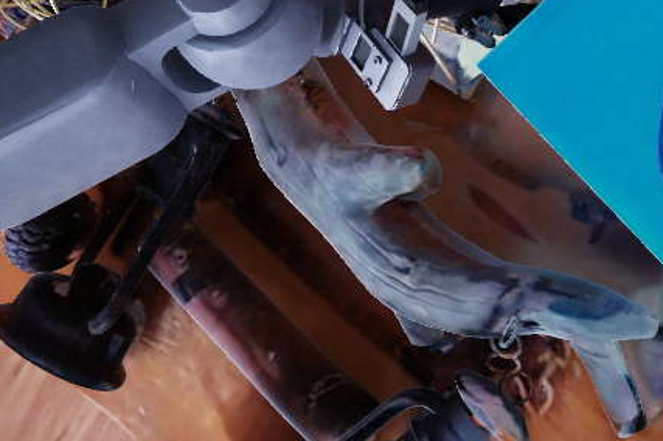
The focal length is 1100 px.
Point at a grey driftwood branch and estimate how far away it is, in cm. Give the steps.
Location: (406, 250)
Edges: (231, 100), (645, 411)
Size in pixels = √((645 − 231)² + (411 − 100)²) = 518 px
True size ≈ 47.2 cm
Distance = focal length × true size ÷ size in pixels = 1100 × 47.2 ÷ 518 = 100.2 cm
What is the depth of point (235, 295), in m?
1.029
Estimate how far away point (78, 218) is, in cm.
113.1
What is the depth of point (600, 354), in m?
0.898
